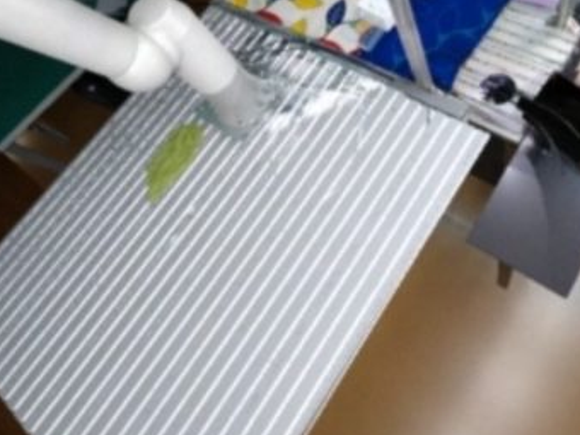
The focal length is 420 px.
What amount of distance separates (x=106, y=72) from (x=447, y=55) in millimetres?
841

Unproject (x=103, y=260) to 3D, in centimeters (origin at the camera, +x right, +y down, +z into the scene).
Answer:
(-45.6, 8.8, 133.1)

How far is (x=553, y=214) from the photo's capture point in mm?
891

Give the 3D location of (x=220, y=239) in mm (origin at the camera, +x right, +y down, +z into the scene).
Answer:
(-145, 38, 1175)

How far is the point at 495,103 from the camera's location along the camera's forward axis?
1022 mm

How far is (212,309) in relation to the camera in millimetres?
1143

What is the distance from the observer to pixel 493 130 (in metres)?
0.991

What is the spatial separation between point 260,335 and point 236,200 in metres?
0.347

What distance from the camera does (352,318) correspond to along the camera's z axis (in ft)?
3.178

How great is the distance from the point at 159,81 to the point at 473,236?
78.8 cm

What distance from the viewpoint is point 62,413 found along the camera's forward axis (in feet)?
4.046

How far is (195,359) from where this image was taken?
44.37 inches

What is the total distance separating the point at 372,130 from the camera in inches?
42.50

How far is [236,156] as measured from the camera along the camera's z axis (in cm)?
123.2

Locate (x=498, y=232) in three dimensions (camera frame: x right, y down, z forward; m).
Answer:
(0.513, 0.034, 0.941)
